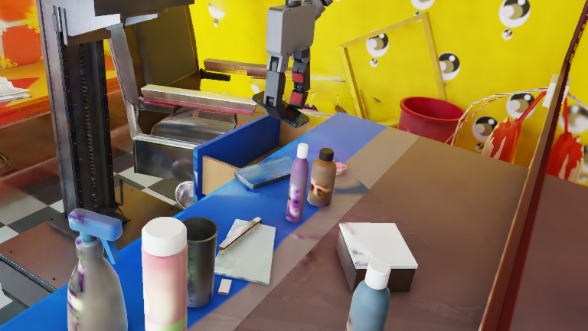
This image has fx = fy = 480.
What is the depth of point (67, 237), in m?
1.53
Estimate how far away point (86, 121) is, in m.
1.41
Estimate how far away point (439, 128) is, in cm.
182.9
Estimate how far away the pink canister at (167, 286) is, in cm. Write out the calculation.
Real size ≈ 5.0 cm
Opposite edges: (143, 286), (186, 286)
Size in pixels = 186 - 143 = 43 px
Depth = focal length · real size / size in pixels = 480 · 5.0 / 43 = 55.8 cm
